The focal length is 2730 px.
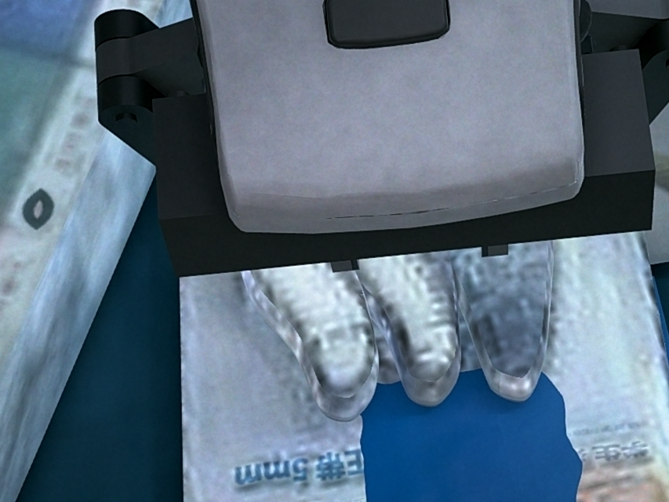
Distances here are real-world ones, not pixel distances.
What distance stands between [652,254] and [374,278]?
0.079 meters

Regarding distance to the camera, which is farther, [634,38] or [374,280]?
[374,280]

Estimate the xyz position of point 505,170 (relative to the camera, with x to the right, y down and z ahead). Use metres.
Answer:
(0.029, -0.014, 0.470)

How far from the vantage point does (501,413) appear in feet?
2.316

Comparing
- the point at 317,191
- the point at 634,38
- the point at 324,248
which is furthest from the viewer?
the point at 634,38

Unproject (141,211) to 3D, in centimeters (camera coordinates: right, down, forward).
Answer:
(-5.4, -1.1, 76.4)

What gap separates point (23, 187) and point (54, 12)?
2.23 inches

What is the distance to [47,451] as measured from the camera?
0.727 m

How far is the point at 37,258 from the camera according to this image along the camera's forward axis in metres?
0.700

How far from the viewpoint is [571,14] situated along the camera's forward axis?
47.4 centimetres

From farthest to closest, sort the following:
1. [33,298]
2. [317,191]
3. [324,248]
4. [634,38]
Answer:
[33,298]
[634,38]
[324,248]
[317,191]

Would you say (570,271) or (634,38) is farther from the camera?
(570,271)

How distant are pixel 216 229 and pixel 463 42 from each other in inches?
2.39

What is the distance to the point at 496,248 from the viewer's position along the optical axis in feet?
2.199

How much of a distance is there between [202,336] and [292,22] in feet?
0.851

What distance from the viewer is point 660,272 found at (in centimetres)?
74.6

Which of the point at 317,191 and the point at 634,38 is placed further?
the point at 634,38

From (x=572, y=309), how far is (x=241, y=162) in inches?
10.35

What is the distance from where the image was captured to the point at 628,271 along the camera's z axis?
726 mm

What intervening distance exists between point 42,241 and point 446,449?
11.6 cm

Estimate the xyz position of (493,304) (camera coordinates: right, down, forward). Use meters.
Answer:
(0.041, 0.014, 0.708)

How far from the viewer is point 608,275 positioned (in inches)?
28.56

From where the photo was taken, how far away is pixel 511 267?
71.3 cm
